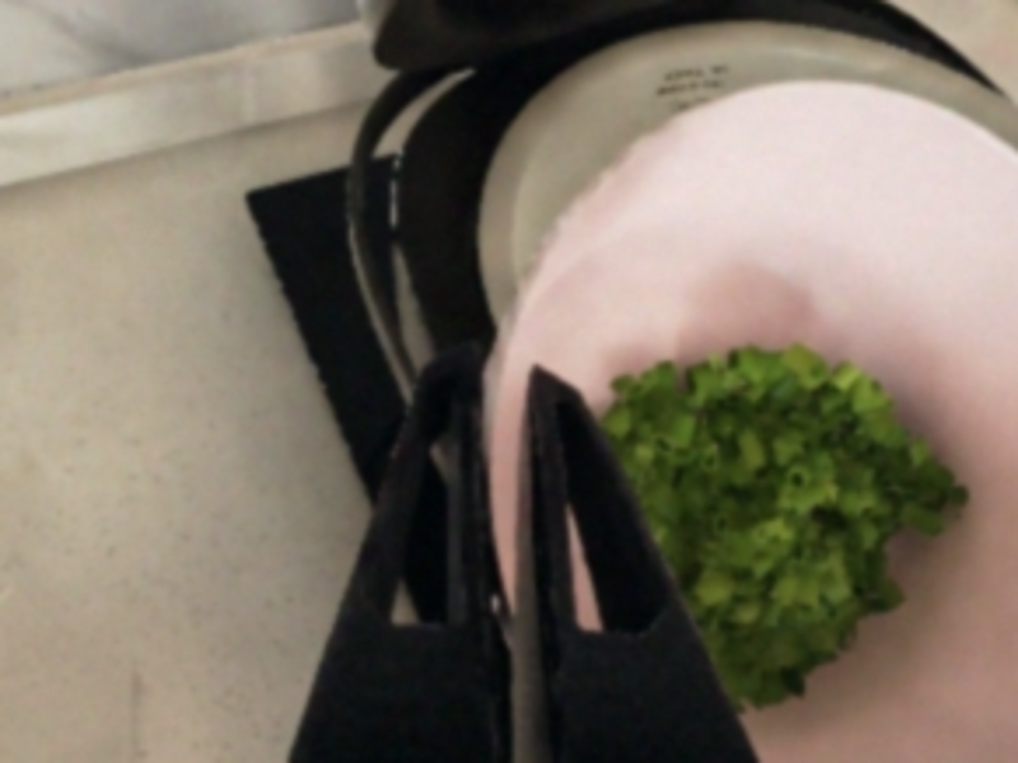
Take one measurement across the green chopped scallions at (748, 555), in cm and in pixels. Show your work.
Real span ≈ 2.8 cm
Edge pixels: (682, 550), (836, 562)
Apparent span = √((836 - 682)² + (562 - 550)²) = 154 px
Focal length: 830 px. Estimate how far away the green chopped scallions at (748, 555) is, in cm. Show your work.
Distance = focal length · real span / apparent span = 830 · 2.8 / 154 = 15.1 cm
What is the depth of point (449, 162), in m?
0.30
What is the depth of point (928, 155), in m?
0.14
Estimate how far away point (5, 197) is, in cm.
47.4
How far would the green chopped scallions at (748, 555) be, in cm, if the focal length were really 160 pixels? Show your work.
Distance = focal length · real span / apparent span = 160 · 2.8 / 154 = 2.9 cm
